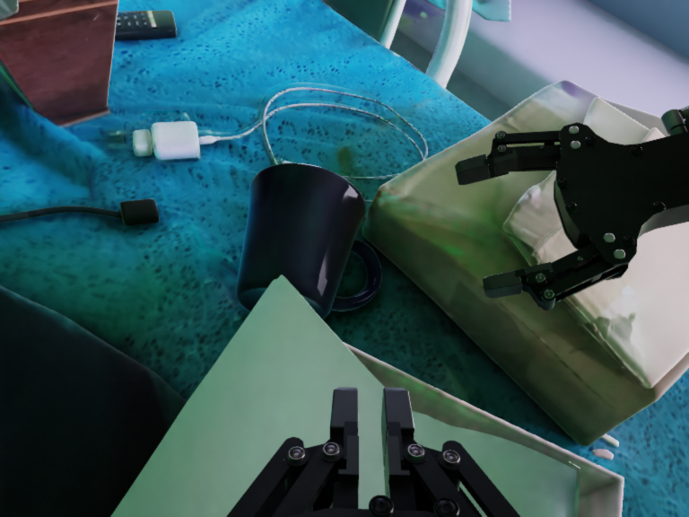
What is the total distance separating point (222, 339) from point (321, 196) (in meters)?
0.135

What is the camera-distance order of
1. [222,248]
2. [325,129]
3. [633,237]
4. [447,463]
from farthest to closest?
1. [325,129]
2. [222,248]
3. [633,237]
4. [447,463]

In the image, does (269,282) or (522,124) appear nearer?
(269,282)

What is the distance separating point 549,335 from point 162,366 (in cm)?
28.1

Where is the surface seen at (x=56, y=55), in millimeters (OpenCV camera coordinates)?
(-248, -176, 443)

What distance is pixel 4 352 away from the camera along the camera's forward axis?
0.326 meters

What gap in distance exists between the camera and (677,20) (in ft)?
5.317

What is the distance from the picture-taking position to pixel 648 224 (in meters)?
0.280

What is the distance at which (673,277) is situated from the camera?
1.242 feet

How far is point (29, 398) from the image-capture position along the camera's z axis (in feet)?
1.035

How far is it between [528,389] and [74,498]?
324mm

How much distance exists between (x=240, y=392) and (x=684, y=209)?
0.258 metres

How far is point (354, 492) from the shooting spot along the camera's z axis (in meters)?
0.138

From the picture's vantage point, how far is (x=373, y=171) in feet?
1.781

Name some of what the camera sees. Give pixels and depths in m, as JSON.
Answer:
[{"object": "dark mug", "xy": [294, 240], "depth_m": 0.369}, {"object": "white charging cable", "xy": [202, 139], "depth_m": 0.506}, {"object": "black cord", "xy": [148, 206], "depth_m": 0.446}, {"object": "black remote control", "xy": [135, 21], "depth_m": 0.599}]

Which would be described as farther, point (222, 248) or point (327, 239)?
point (222, 248)

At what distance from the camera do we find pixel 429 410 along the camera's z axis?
1.082 feet

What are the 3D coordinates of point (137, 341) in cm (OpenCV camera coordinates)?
(-15.5, 6.2, 38.5)
